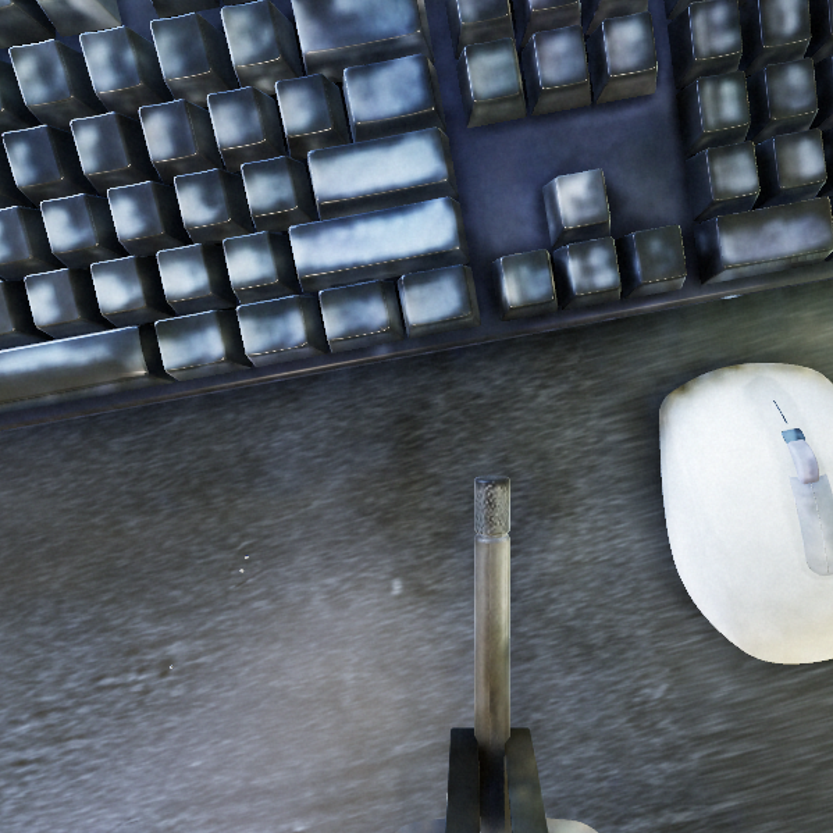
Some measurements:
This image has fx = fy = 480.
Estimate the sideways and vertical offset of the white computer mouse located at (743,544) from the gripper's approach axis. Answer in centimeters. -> 7.3 to the right, then 5.5 up
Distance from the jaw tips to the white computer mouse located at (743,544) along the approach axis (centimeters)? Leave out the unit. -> 1.1
